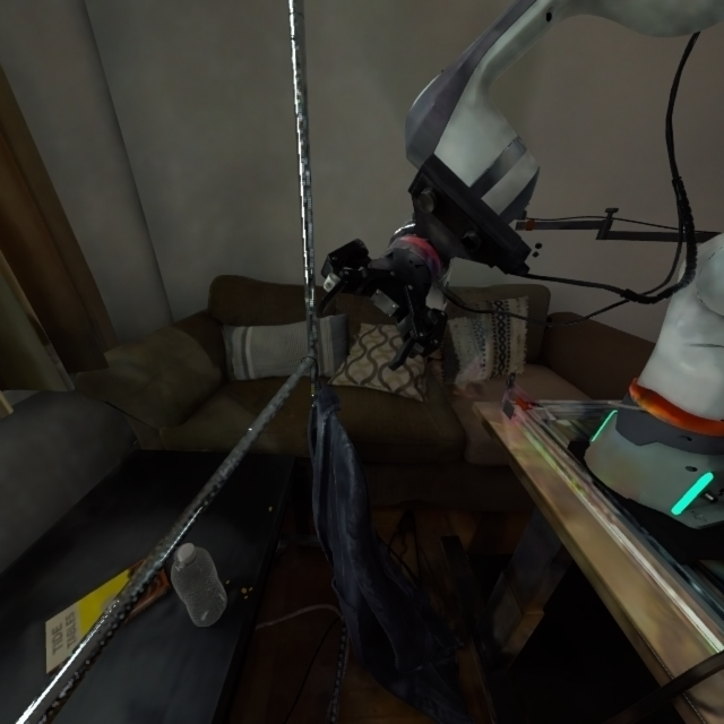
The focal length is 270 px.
Question: please estimate depth for the clothes rack at column 55, row 689
Answer: 171 mm

Question: Tell me the distance from the camera to the water bottle at column 199, row 589.
Answer: 464 mm

Question: closer to camera: point column 345, row 593 or point column 166, row 670?
Answer: point column 166, row 670

Question: how much farther is point column 316, row 567 compared to point column 300, row 43
Answer: 576 mm

